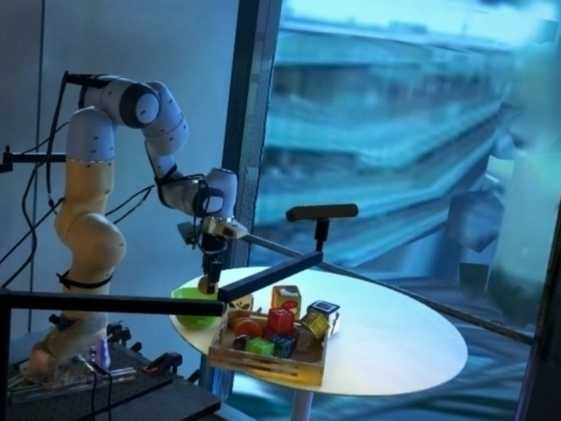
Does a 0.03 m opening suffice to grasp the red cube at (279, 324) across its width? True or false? false
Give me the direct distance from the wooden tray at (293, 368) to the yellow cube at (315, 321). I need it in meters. 0.2
